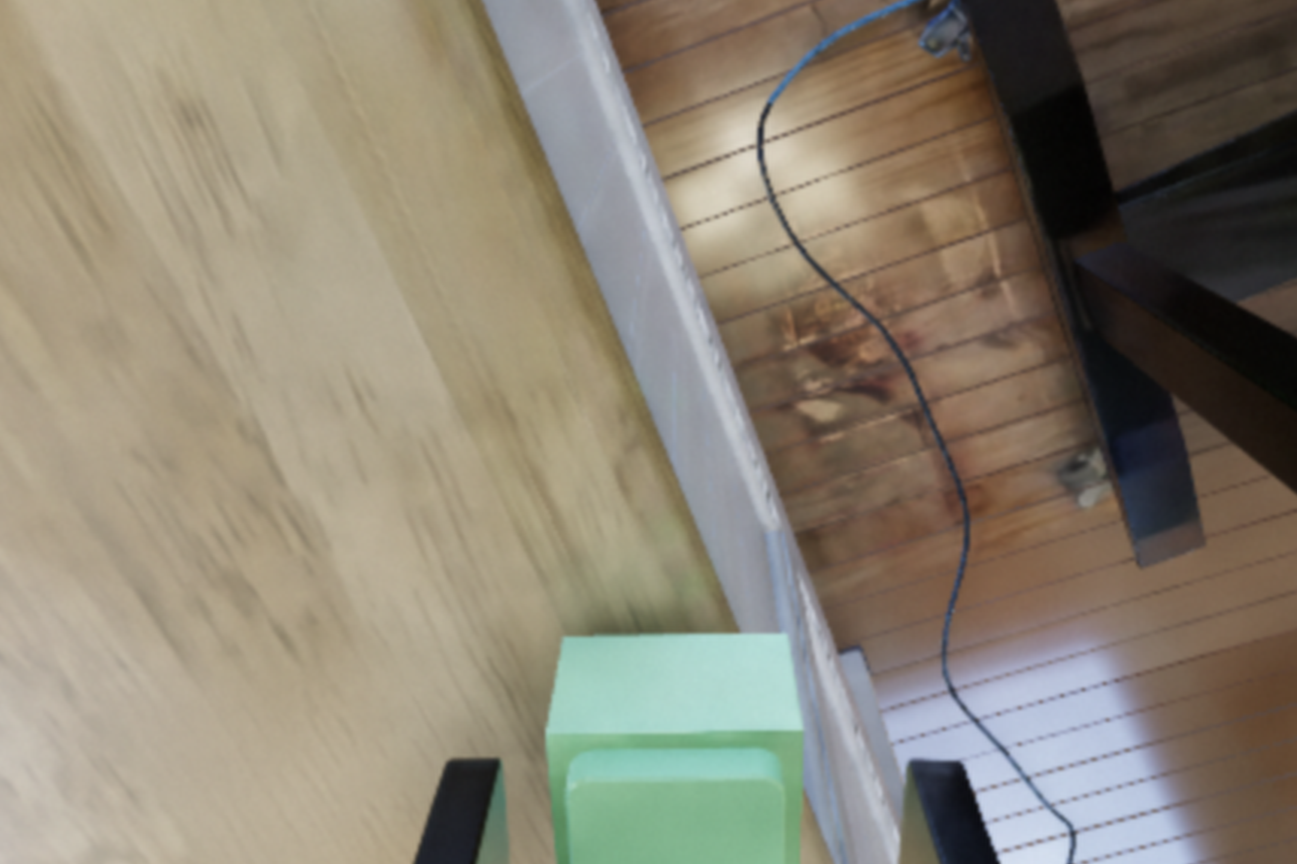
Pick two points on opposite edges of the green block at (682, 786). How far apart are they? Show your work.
Real size ≈ 3.2 cm
Endpoints: (548, 786), (802, 786)
Apparent size = 802 − 548 = 254 px
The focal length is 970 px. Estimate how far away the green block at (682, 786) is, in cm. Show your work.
Distance from the camera = focal length × real size / apparent size = 970 × 3.2 / 254 = 12.2 cm
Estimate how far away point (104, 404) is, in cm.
12.5
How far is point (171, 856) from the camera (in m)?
0.151
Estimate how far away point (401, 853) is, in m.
0.150
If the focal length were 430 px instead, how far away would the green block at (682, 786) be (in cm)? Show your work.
Distance from the camera = focal length × real size / apparent size = 430 × 3.2 / 254 = 5.4 cm
